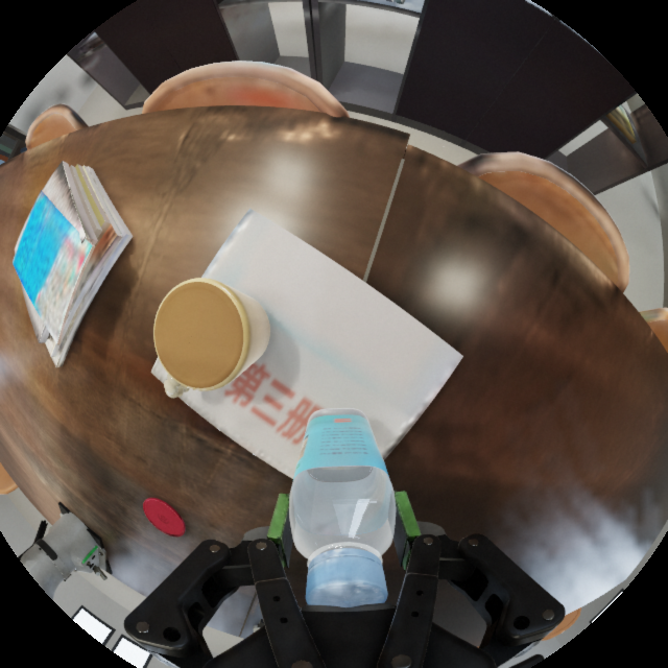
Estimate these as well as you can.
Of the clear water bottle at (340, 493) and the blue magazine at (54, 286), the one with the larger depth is the blue magazine.
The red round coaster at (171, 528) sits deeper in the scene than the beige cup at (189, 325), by 13.6 cm.
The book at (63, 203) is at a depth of 21.6 cm.
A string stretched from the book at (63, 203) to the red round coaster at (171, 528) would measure 56.8 cm.
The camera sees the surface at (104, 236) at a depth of 26.4 cm.
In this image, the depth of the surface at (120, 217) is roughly 29.7 cm.
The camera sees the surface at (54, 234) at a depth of 21.6 cm.
